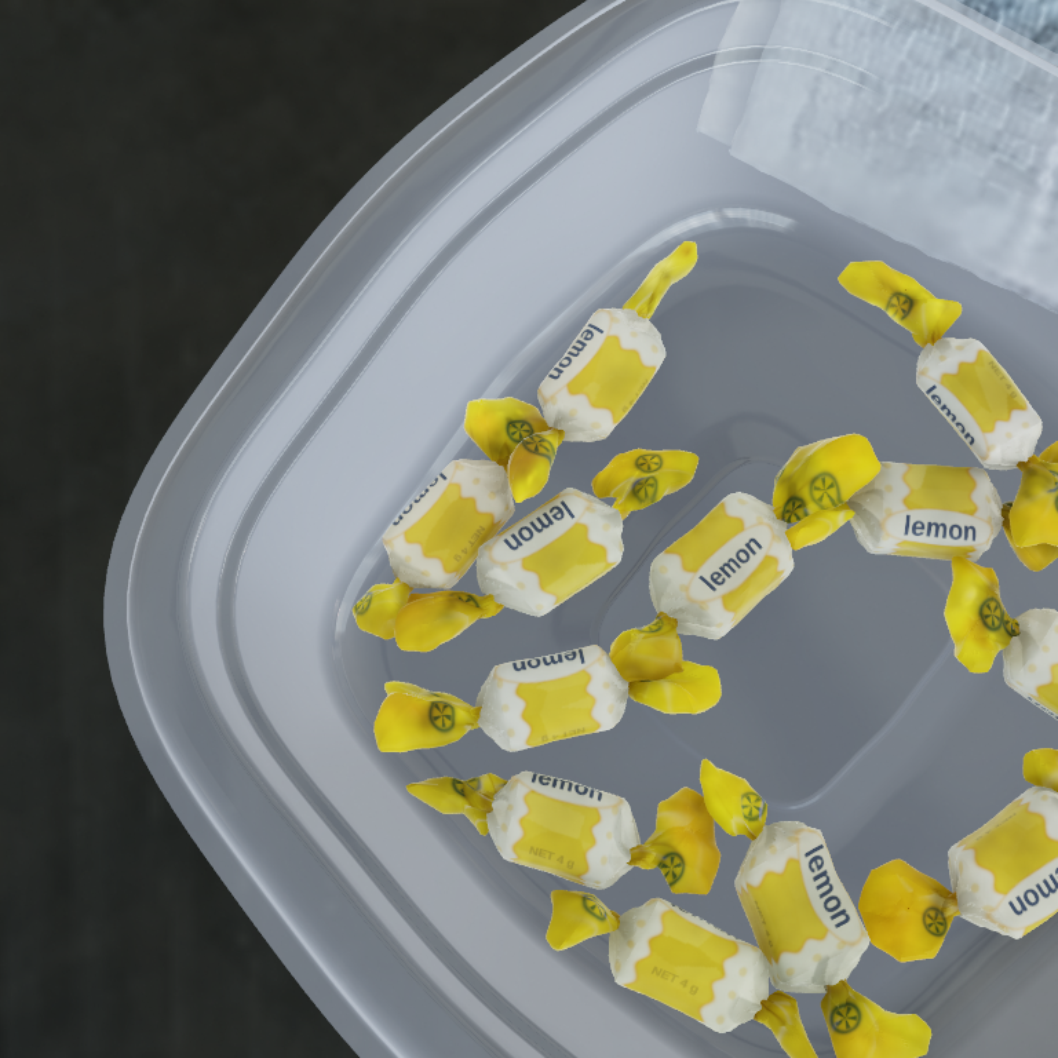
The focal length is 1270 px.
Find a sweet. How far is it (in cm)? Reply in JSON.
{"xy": [699, 598], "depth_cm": 21.0}
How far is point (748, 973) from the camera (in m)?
0.200
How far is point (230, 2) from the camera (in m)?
0.256
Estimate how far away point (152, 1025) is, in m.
0.215
